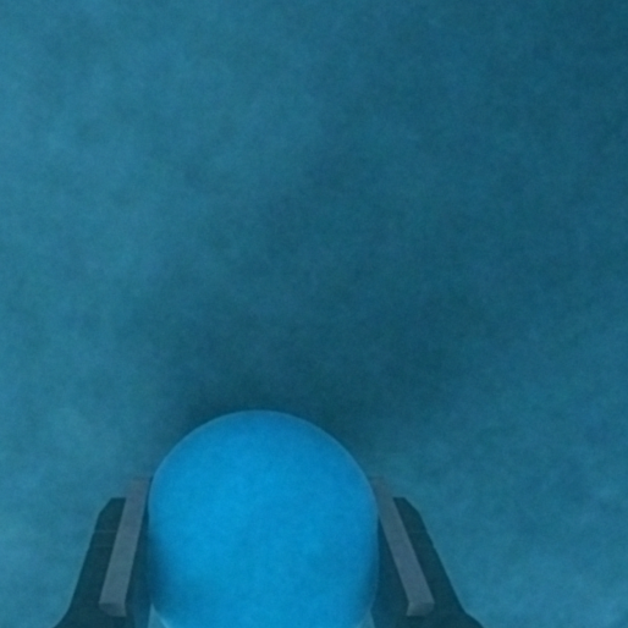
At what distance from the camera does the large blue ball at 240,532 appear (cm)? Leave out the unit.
9.7
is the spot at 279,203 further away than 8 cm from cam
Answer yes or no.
Yes
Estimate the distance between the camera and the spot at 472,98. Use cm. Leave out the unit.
12.2
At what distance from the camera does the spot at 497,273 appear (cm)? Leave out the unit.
14.2
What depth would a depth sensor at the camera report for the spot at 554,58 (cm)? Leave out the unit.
12.1
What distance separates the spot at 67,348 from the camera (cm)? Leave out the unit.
12.8
